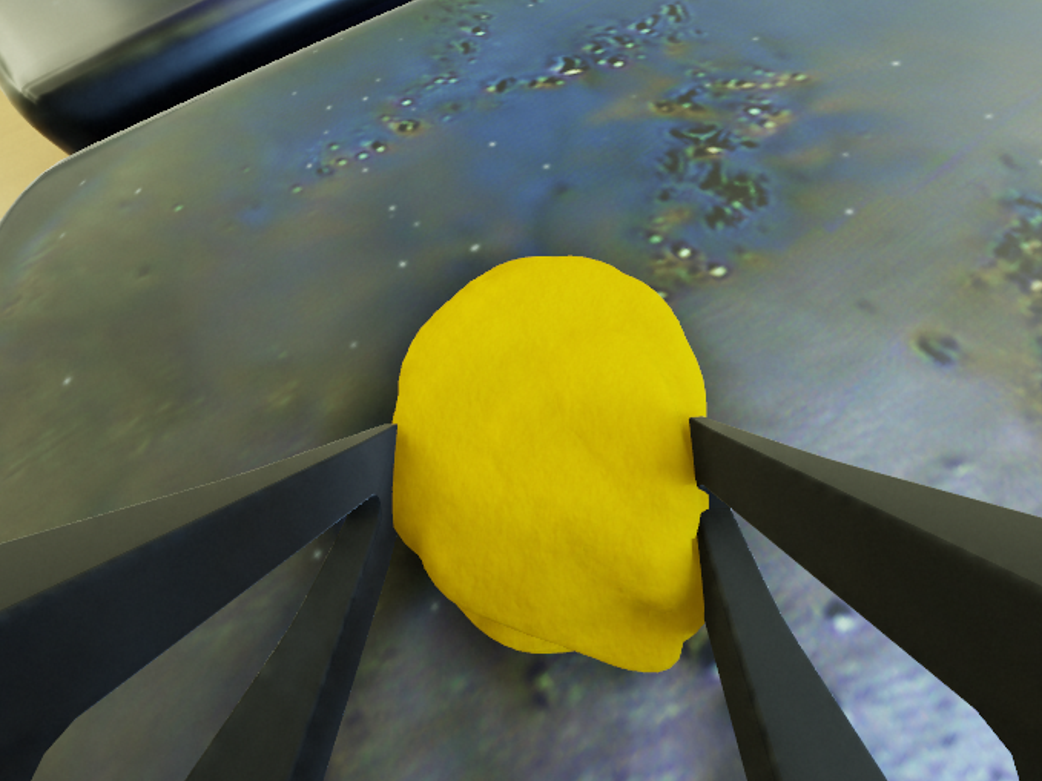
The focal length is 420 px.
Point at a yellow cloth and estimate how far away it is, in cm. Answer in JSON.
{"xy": [562, 458], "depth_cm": 7.1}
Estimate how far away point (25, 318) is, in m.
0.113
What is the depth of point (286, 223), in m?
0.124
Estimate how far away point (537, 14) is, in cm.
16.1
